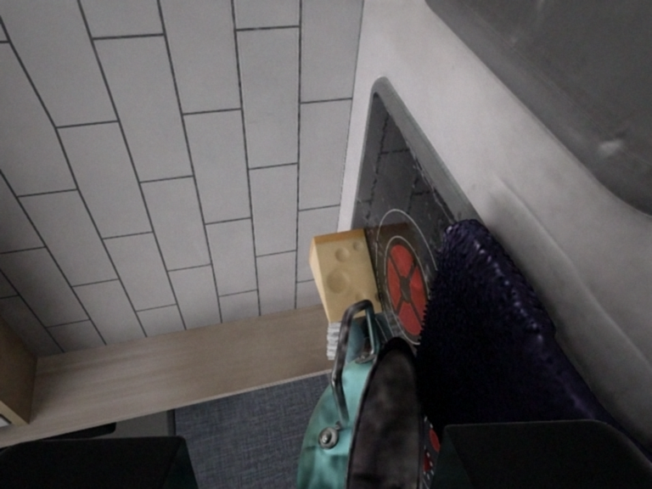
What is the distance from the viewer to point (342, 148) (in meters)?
0.336

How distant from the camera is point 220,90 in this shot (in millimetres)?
278

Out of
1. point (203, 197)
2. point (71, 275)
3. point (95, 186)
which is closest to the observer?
point (95, 186)

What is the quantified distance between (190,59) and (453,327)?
205 mm

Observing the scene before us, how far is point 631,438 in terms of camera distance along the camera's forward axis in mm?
109

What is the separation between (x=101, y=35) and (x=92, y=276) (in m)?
0.200

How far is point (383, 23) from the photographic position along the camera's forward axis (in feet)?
0.784

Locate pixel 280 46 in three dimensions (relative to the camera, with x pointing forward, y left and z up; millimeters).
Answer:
(267, 27, 116)

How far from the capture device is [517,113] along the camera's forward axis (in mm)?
148

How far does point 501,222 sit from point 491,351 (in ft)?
0.157

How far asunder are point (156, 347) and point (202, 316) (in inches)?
2.07

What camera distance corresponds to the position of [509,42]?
0.140 metres

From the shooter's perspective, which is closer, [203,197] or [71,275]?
[203,197]

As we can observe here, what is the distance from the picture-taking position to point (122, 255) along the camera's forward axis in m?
0.359

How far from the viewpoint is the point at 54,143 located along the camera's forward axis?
0.905 feet

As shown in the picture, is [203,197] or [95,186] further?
[203,197]

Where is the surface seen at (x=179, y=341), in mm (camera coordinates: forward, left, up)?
(449, 144, -95)
